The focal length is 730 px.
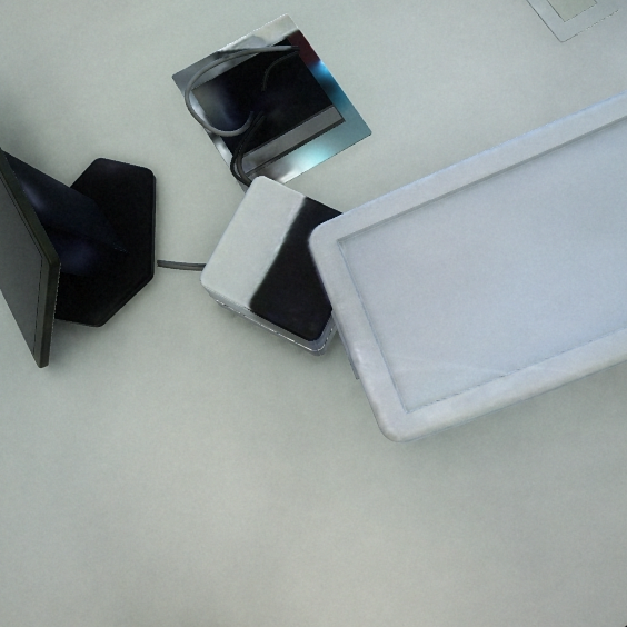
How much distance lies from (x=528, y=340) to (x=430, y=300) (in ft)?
0.273

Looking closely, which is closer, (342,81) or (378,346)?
(378,346)

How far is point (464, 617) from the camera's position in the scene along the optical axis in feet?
2.084

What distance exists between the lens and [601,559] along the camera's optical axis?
0.641 meters

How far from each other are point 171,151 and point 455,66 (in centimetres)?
30.9

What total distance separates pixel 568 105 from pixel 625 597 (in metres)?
0.468

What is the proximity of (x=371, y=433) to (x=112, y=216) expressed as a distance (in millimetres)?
329

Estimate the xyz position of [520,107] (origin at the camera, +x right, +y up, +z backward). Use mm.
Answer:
(211, 210, -749)

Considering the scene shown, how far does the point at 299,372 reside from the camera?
693 millimetres

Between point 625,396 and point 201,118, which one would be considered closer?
point 625,396

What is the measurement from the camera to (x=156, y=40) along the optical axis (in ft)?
2.588

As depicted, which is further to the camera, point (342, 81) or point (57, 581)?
point (342, 81)

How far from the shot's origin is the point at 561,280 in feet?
1.928

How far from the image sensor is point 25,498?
0.677 meters

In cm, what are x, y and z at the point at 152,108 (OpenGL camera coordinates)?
(-17.0, 21.7, -76.9)

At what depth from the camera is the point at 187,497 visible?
670mm

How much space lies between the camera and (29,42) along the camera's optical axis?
2.612 feet
